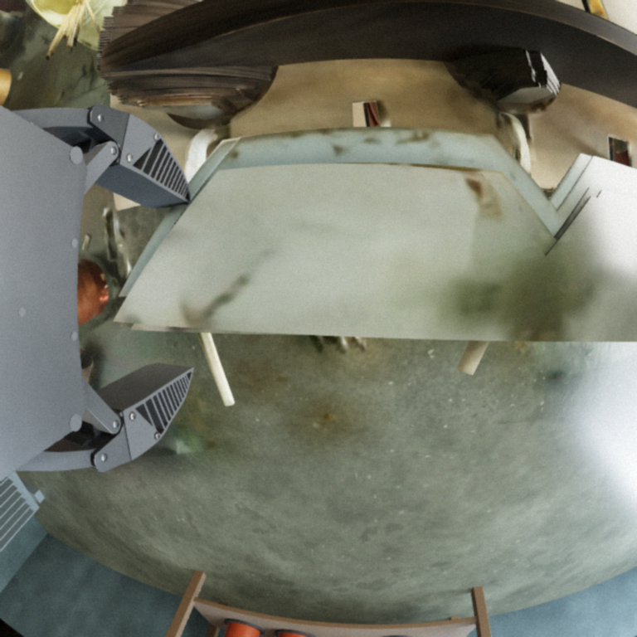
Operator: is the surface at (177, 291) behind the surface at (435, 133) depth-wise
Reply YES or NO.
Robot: YES
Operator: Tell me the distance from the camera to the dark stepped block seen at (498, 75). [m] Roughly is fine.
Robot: 0.12 m
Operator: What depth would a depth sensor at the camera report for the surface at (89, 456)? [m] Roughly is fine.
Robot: 0.08 m
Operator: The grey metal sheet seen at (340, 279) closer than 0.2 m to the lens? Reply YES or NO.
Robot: YES
